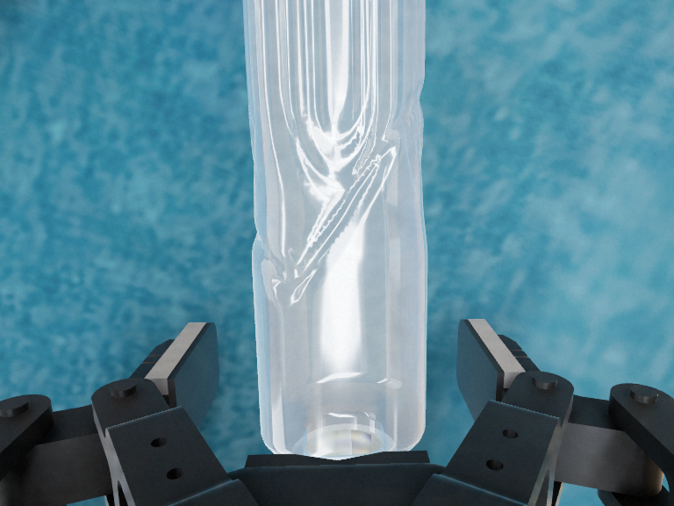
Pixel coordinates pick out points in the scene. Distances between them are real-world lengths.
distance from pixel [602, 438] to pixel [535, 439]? Around 3.1 cm
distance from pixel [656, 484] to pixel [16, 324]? Around 19.7 cm
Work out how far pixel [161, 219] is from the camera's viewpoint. Around 17.7 cm
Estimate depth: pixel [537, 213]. Around 17.5 cm
